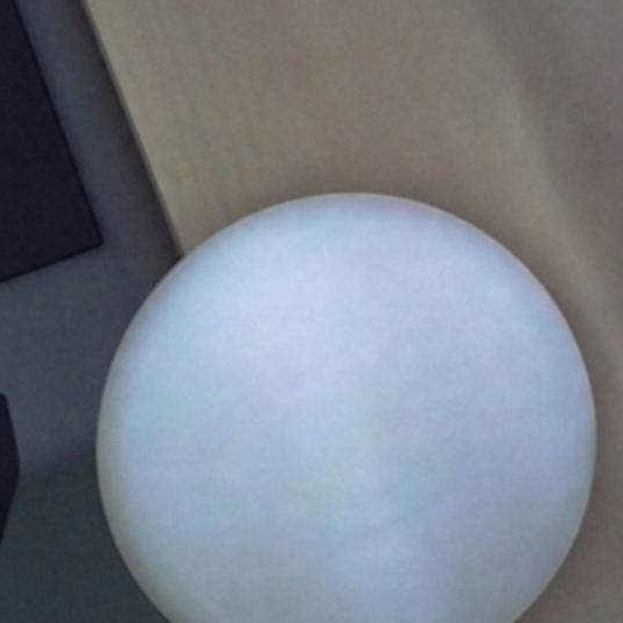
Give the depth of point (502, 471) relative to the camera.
105 mm.
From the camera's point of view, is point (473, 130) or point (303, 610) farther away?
Point (473, 130).
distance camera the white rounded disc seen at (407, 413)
105 mm.
